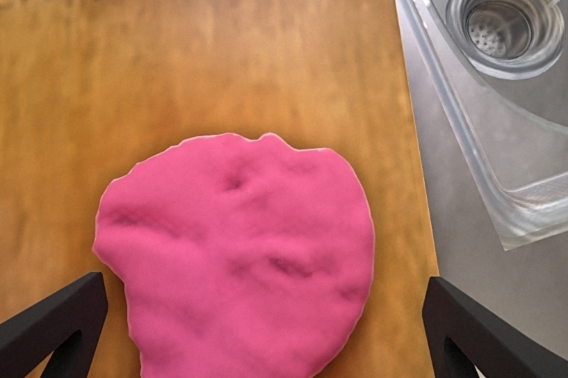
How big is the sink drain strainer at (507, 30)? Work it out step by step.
Actual size ≈ 6.6 cm
Edge pixels: (465, 30), (531, 30)
Apparent size = 531 - 465 = 66 px
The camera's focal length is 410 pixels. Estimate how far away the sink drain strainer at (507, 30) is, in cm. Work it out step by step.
Depth = focal length × actual size / apparent size = 410 × 6.6 / 66 = 41.0 cm
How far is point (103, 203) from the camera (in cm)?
12.2
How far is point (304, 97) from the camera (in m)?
0.155
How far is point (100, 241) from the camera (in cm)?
11.9
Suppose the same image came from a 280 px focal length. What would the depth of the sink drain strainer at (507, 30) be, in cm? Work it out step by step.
Depth = focal length × actual size / apparent size = 280 × 6.6 / 66 = 28.0 cm
